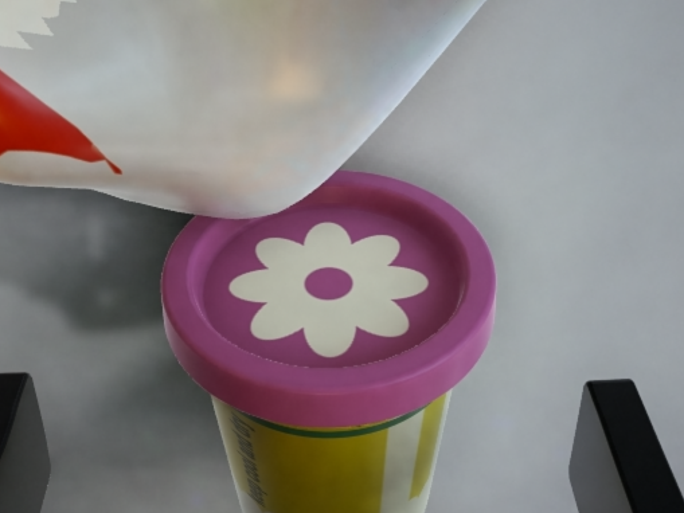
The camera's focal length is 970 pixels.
1. Along the viewing direction, how far away is pixel x=100, y=477? Roughly is fine.
21 cm.
2. Find the distance between pixel x=555, y=219 and the camera. Roughly is fine.
18 cm.
3. I'm wondering how far pixel x=555, y=219 is from pixel x=604, y=71. Roughly is fine.
3 cm.
4. Measure how far pixel x=100, y=477 and pixel x=680, y=12 are from each other. Roughly is fine.
15 cm.
